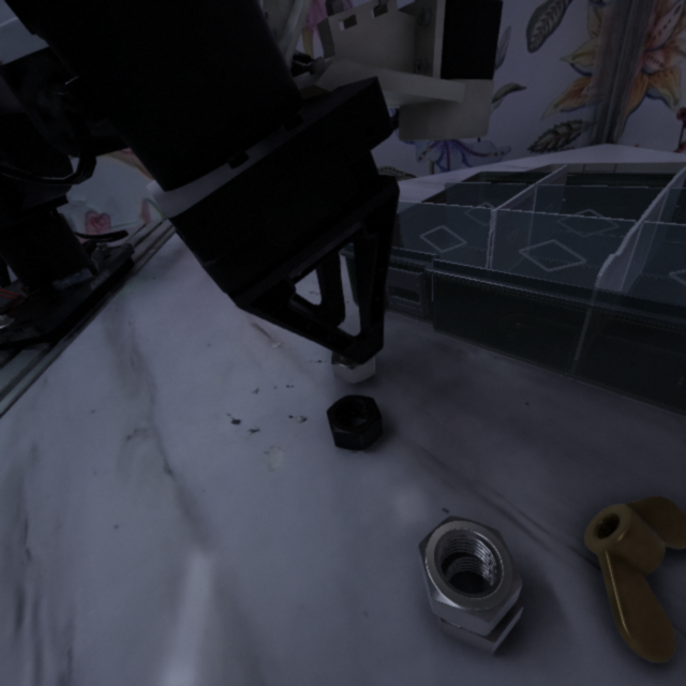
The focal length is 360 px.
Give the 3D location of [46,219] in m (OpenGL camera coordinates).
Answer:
(-0.273, 0.114, -0.329)

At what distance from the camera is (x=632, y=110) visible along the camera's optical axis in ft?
1.872

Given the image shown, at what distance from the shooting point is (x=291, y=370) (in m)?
0.217

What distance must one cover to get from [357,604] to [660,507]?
0.332 ft

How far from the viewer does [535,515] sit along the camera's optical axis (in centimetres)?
12.7

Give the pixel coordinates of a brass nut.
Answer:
(630, 538)

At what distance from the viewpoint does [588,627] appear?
0.327ft

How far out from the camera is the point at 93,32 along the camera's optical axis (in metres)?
0.083

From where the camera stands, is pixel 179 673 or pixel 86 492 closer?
pixel 179 673

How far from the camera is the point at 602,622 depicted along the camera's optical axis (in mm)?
100

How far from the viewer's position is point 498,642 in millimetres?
96

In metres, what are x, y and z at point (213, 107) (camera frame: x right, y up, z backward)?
(-0.034, 0.062, -0.095)

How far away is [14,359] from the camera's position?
0.288 metres

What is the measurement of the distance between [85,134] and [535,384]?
0.203 m

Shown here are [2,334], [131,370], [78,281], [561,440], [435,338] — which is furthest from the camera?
[78,281]

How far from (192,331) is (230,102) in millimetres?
207

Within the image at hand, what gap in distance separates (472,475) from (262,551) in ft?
0.280

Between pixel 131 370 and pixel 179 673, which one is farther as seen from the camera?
pixel 131 370

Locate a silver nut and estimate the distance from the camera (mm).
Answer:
(478, 543), 102 mm
